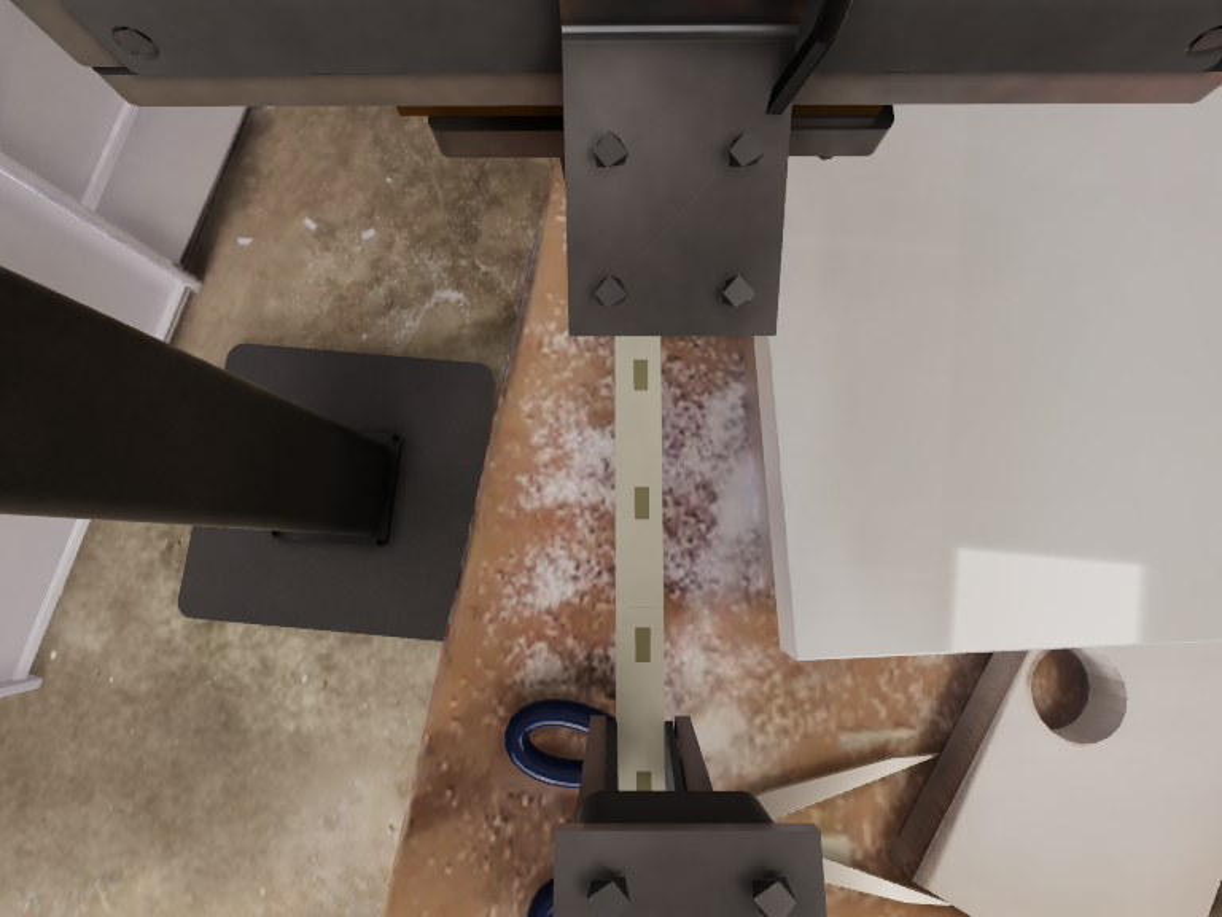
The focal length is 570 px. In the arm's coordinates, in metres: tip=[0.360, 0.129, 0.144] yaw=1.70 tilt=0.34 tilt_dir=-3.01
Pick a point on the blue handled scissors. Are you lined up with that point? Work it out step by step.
Blue handled scissors: at (546, 714)
Where the gripper would land: (630, 677)
Gap right in the image: about -0.033 m
Gap up in the image: about -0.011 m
Image right, in the arm's axes = (cos(yaw), sin(yaw)) = (cos(1.70), sin(1.70)) = (-0.129, 0.992)
Image up, in the arm's axes = (-sin(yaw), cos(yaw)) = (-0.992, -0.129)
Move = gap right * image right + gap up * image up = -0.033 * (-0.129, 0.992) + (-0.011) * (-0.992, -0.129) = (0.015, -0.031) m
New position = tip + move = (0.360, 0.129) + (0.015, -0.031) = (0.375, 0.098) m
Distance to move = sqrt(0.015^2 + (-0.031)^2) = 0.034 m
Lined up (within 0.02 m)? 0.034 >= 0.02, so no
